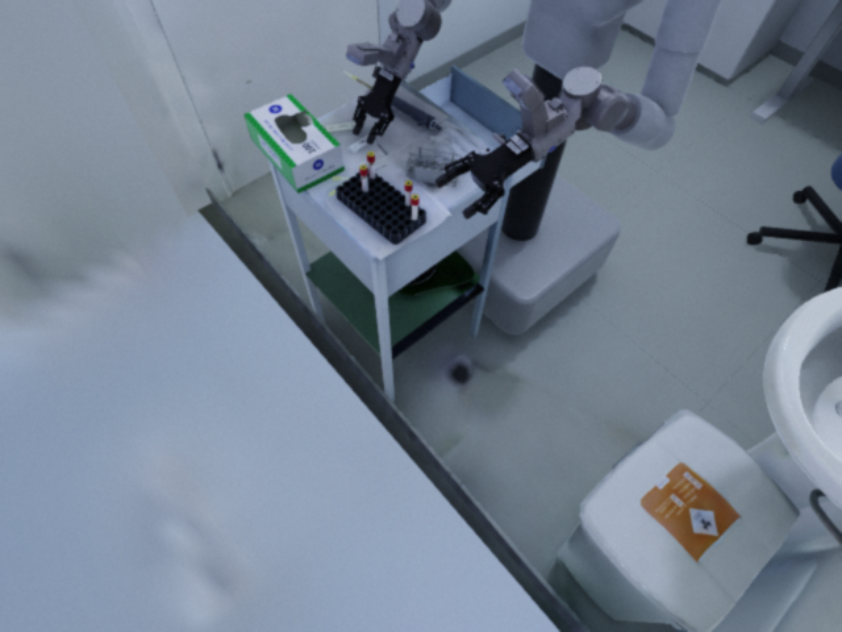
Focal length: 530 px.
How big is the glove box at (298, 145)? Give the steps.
True span: about 21.7 cm
Endpoints: (264, 105), (327, 178)
Apparent span = sqrt((327 - 264)^2 + (178 - 105)^2) = 96 px
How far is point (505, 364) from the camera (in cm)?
179.6
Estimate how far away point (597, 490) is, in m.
1.115
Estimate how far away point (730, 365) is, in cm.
180.8
